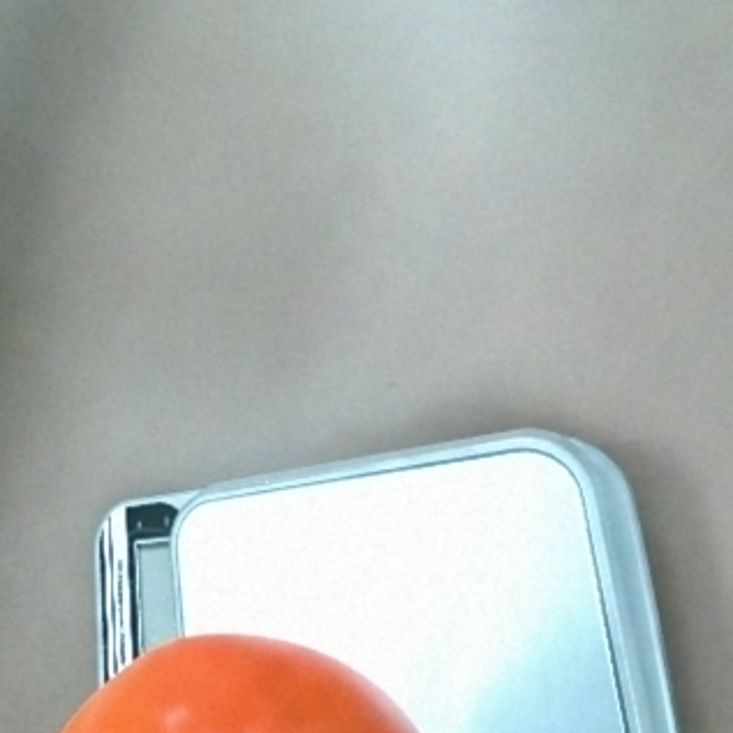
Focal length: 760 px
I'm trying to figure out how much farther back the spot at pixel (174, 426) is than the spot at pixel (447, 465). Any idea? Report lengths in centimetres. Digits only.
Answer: 8.8
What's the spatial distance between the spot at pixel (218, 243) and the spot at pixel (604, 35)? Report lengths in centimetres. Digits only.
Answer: 16.4
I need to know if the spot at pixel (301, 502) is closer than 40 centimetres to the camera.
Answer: Yep
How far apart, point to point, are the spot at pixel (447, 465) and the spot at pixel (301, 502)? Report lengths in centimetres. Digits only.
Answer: 5.0
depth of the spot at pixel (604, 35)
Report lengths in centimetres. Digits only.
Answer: 28.1
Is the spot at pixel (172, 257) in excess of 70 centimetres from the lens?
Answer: Nope
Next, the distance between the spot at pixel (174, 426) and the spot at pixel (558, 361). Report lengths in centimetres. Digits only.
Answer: 15.8
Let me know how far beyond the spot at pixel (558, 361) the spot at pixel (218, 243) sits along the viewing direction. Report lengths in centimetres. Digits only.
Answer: 6.2
